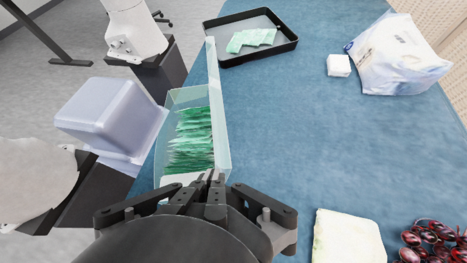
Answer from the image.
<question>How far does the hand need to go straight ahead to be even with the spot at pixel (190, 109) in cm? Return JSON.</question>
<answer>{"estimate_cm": 19.9}</answer>
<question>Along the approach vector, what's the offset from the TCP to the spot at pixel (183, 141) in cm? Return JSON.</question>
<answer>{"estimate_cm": 14.9}</answer>
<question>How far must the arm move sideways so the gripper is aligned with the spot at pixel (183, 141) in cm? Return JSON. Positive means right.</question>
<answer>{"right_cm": -7.7}</answer>
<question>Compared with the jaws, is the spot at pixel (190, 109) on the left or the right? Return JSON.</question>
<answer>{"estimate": "left"}</answer>
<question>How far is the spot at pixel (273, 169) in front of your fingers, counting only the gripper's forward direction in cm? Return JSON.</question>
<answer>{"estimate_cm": 16.1}</answer>
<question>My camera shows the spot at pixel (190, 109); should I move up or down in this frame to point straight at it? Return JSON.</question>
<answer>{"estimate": "up"}</answer>
